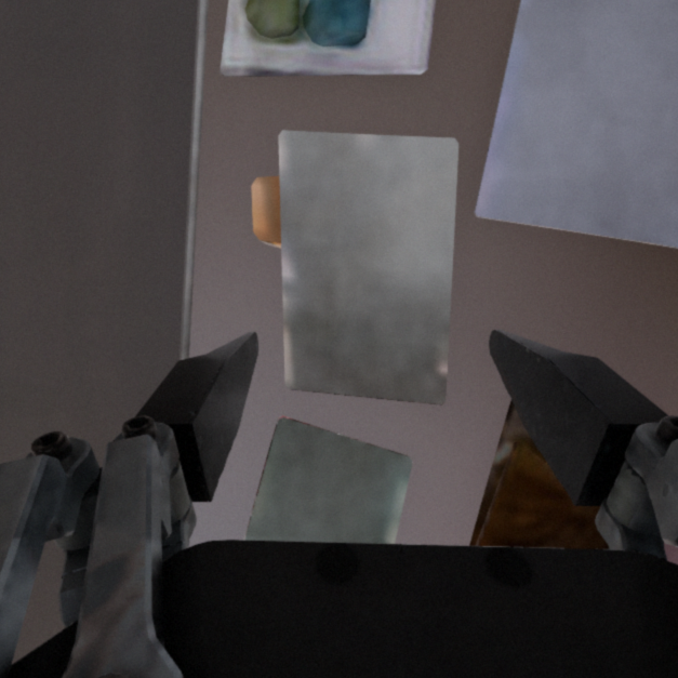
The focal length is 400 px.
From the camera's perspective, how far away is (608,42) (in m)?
0.143

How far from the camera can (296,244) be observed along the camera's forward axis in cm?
14.3

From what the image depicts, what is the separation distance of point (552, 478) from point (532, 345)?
6.6 cm

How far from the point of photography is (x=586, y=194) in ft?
0.468

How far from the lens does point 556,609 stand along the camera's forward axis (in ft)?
0.126

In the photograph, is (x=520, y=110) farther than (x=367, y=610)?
Yes

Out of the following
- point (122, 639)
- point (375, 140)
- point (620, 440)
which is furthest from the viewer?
point (375, 140)

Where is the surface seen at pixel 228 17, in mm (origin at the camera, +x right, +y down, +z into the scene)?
(-39, -106, 150)

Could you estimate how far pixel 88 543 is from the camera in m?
0.063

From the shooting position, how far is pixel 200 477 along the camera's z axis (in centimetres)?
7.6

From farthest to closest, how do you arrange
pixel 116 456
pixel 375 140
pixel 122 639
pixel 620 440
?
pixel 375 140
pixel 620 440
pixel 116 456
pixel 122 639

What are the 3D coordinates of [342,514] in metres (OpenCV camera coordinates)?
(0.000, 0.069, 0.143)

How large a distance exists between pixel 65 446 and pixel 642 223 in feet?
0.574

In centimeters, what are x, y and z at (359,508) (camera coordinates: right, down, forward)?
(0.7, 6.7, 14.4)

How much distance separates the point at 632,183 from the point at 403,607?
15.7cm

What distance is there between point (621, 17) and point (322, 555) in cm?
18.2

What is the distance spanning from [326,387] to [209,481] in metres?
0.074

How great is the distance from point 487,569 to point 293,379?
11.2 cm

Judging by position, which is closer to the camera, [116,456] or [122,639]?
[122,639]

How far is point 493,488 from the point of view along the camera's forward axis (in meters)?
0.146

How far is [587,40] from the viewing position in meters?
0.143

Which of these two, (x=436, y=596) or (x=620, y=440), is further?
(x=620, y=440)

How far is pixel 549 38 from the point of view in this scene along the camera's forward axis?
0.143 m
